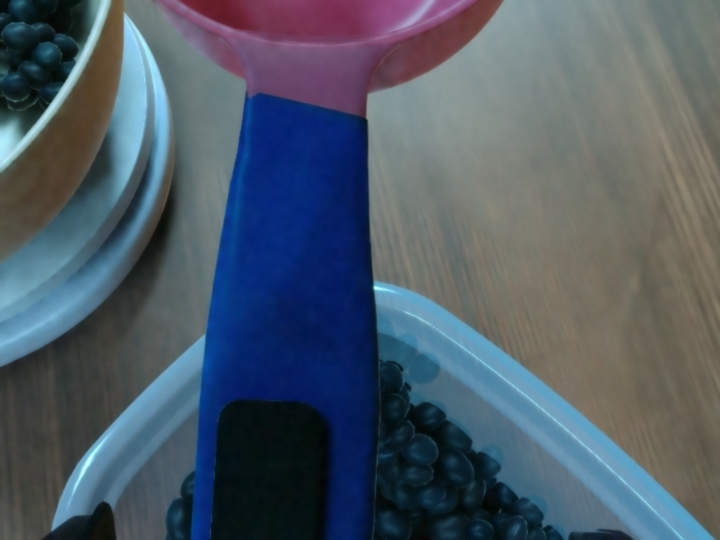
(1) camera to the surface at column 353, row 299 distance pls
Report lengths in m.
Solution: 0.117
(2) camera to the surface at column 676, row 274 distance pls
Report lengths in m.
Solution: 0.285
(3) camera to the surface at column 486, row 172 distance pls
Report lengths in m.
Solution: 0.297
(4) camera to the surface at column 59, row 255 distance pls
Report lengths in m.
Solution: 0.245
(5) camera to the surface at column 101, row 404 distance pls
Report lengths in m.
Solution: 0.267
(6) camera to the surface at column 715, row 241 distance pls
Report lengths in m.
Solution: 0.290
